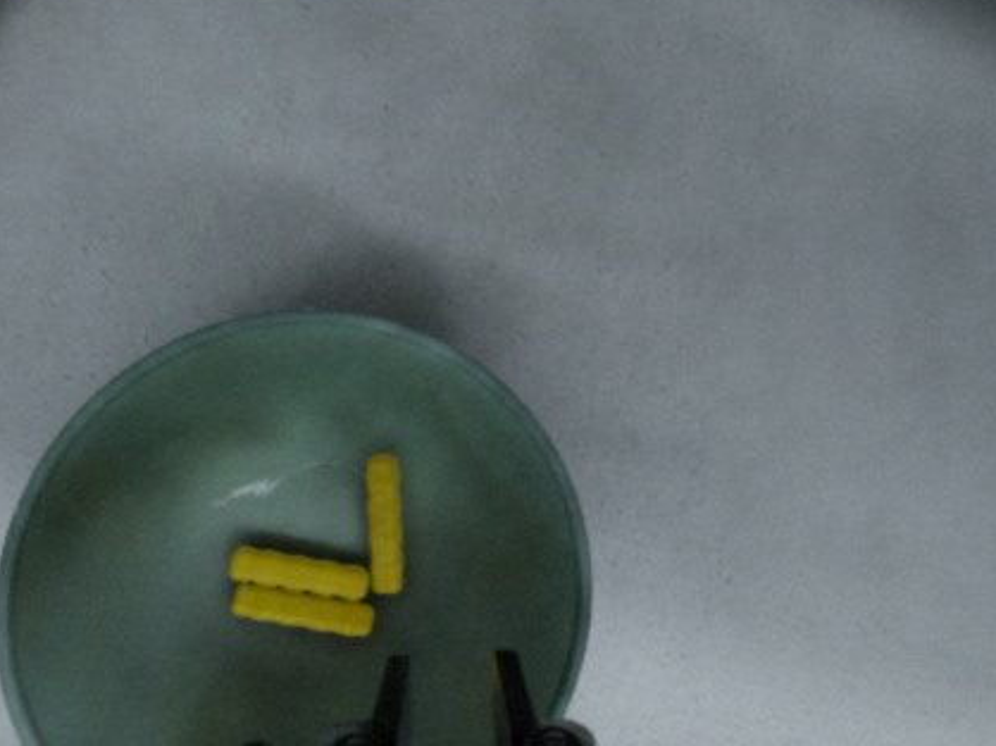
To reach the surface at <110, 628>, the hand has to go left.
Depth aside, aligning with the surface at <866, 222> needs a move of 19.3 centimeters to the right and 14.2 centimeters up.
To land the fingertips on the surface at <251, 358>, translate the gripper 6.6 centimeters to the left, 8.5 centimeters up and 4.2 centimeters forward.
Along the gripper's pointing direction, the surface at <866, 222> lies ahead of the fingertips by 13.2 centimeters.
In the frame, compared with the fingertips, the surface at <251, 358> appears higher.
